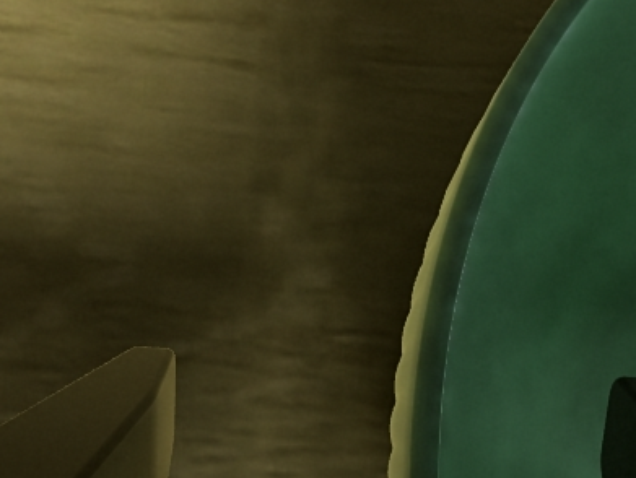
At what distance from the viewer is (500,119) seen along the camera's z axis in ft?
0.310

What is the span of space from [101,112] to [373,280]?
4.7 cm

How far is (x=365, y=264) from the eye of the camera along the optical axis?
0.536 ft

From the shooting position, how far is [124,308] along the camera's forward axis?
157 mm

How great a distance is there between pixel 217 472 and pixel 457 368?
38mm

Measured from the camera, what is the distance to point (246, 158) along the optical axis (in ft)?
0.536

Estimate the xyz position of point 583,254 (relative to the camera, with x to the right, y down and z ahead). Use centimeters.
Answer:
(3.7, 0.2, 15.8)

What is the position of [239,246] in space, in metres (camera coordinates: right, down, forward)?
(-0.011, 0.001, 0.161)

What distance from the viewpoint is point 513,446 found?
0.152m

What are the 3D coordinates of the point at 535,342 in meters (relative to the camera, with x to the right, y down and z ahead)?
(0.030, 0.014, 0.155)

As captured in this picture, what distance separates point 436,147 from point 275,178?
25 millimetres

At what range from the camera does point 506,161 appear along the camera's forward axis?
0.417 ft

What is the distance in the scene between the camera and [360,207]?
0.165m

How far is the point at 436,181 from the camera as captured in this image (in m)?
0.168

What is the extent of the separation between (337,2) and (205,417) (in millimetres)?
66

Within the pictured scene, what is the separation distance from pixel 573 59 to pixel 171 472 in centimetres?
7.7

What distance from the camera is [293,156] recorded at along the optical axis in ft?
0.540
